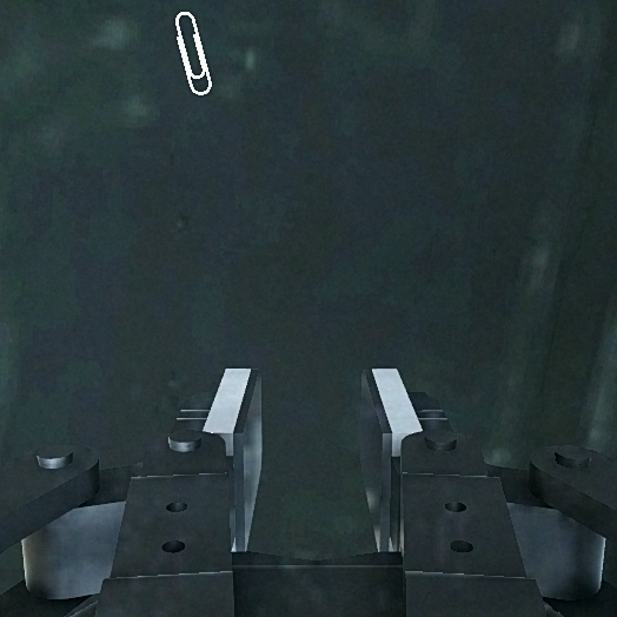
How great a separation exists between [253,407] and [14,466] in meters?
0.048

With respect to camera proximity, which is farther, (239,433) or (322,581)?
(239,433)

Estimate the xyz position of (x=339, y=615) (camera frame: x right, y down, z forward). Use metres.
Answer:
(0.003, 0.032, 0.086)

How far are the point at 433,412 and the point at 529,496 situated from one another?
35mm

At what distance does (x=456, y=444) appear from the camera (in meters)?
0.126

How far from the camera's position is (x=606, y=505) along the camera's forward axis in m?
0.108

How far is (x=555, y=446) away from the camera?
4.97 inches

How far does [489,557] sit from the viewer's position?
0.086 meters

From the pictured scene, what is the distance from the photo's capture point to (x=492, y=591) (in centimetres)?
7.5

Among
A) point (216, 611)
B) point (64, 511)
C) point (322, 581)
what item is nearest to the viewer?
point (216, 611)

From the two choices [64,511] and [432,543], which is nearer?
[432,543]

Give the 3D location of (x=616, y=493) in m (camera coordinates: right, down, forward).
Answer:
(0.041, 0.025, 0.111)

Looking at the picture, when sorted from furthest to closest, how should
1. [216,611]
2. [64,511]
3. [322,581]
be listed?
[64,511], [322,581], [216,611]

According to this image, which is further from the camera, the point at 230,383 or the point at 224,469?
the point at 230,383

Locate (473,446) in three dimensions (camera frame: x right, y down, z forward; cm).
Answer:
(2.5, 2.1, 12.6)

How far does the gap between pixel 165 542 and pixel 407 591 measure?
2.8cm

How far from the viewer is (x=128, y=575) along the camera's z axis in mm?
82

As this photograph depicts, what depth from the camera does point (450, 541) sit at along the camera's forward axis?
0.292ft

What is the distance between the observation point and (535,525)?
0.119 m

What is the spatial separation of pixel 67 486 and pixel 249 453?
0.038m

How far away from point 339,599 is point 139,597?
0.024 meters

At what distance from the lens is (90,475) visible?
119 mm

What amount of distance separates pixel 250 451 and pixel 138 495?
4.9 cm
